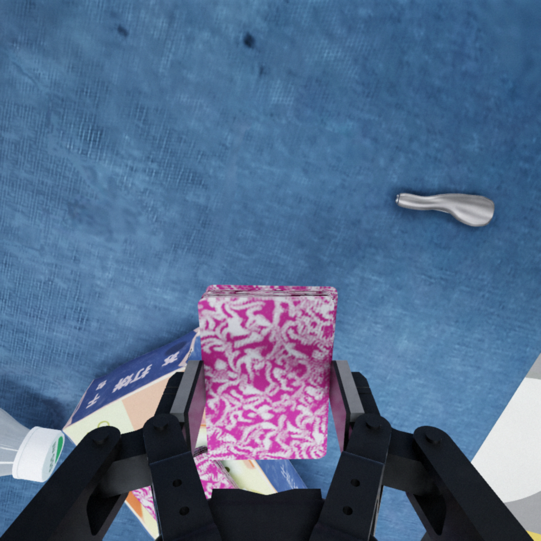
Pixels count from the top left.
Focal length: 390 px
> What's the depth of the small metallic utensil at pixel [462, 205] in this frame?
[A] 17cm [B] 12cm [C] 24cm
C
> Find the real distance, not the image one, between the small metallic utensil at pixel [462, 205] and point [39, 521].
[A] 41cm [B] 66cm [C] 25cm [D] 15cm
C
> What distance separates point [351, 114] from the camera?
[A] 48cm [B] 23cm
B
> From where this photo was taken, how far away is point [106, 81]?
[A] 38cm [B] 107cm [C] 64cm [D] 23cm
D
> How far off is point [227, 89] from point [351, 114]?
[A] 5cm [B] 7cm [C] 10cm
B
> Is point [39, 521] farther from the camera than point [52, 351], or is it the other way around?
[A] point [52, 351] [B] point [39, 521]
A
